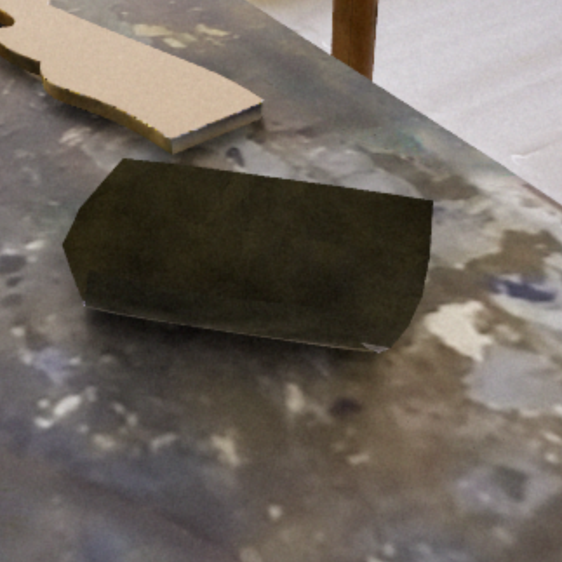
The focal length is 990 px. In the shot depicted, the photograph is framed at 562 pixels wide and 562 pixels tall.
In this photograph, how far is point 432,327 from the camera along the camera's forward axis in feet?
0.754

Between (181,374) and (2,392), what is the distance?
3.9 cm

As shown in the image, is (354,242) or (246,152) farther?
(246,152)

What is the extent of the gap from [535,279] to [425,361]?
0.042 meters

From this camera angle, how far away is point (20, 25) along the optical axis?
333 mm

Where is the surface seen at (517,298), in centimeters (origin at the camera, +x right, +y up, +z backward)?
(5.7, -0.4, -23.8)

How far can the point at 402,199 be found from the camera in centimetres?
23.1

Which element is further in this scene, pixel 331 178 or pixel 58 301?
pixel 331 178

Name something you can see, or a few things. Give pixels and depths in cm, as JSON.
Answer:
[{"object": "black folded sandpaper", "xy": [188, 268], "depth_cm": 23.7}]

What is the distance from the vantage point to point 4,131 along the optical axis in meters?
0.294

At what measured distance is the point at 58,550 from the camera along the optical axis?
0.596 ft

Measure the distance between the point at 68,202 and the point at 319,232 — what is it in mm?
74

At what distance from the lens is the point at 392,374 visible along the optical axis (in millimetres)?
218

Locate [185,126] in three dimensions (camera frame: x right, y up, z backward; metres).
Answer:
(-0.027, 0.044, -0.285)

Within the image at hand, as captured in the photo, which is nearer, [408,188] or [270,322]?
[270,322]

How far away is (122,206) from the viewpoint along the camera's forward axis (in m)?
0.242

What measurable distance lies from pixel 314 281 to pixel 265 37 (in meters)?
0.136

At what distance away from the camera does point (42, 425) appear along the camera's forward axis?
206 millimetres
